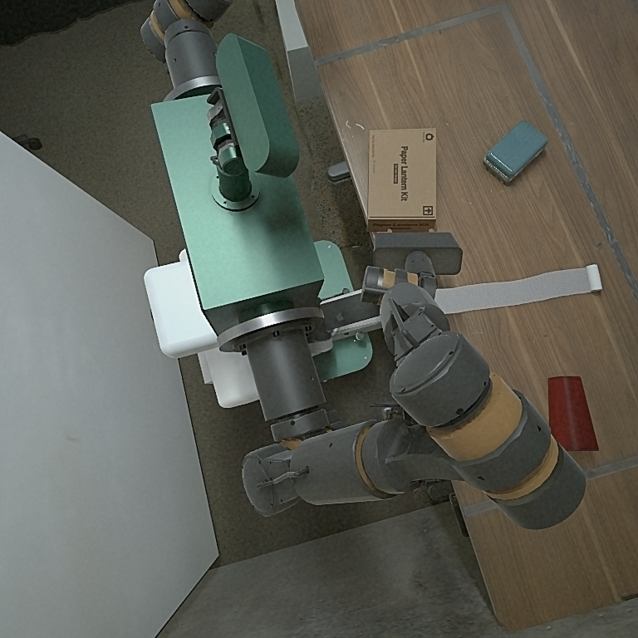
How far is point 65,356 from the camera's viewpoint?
1.07m

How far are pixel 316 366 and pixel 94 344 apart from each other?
70.9 cm

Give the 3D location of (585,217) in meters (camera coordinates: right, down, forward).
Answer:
(0.567, -0.217, 0.922)

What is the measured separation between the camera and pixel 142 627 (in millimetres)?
1068

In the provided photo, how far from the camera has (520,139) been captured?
914 millimetres

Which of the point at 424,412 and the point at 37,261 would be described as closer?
the point at 424,412

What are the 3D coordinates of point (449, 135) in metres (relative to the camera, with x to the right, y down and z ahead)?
(0.295, -0.413, 0.977)

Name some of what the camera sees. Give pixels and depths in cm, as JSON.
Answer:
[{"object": "blue case", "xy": [518, 143], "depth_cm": 91.3}, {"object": "white bandage", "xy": [574, 280], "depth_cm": 90.0}, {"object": "red cup", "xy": [563, 393], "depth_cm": 81.2}, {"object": "brown cardboard package", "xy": [402, 163], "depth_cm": 90.6}]

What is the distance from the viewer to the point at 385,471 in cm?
37.3

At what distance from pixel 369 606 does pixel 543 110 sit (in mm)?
1227

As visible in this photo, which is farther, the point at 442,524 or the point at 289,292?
the point at 442,524

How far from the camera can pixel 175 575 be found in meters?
1.29

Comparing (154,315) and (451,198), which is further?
(451,198)

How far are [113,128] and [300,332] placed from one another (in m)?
1.92

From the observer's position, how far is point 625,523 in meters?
0.82

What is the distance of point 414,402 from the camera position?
0.29 meters

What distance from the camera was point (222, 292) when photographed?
0.57 meters

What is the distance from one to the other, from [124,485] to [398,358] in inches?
42.68
